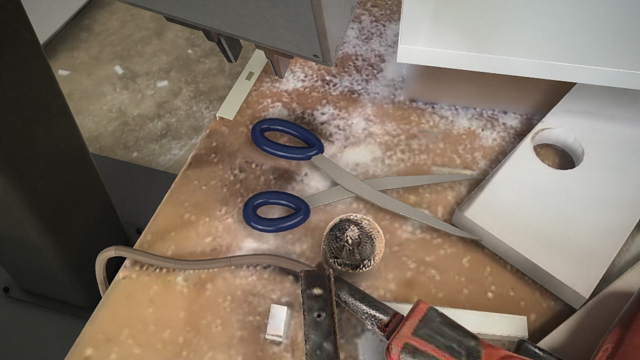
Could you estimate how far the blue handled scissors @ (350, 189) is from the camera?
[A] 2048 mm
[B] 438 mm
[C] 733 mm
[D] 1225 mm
B

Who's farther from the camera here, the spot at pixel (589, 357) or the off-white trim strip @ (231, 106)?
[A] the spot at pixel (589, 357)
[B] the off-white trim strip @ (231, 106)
B

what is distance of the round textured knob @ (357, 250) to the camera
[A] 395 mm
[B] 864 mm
A

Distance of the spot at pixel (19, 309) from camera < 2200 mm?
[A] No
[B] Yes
B

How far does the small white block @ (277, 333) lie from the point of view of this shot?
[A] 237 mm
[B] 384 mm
B

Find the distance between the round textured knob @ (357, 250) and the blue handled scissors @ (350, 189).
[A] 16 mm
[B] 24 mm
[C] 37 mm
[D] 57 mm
D

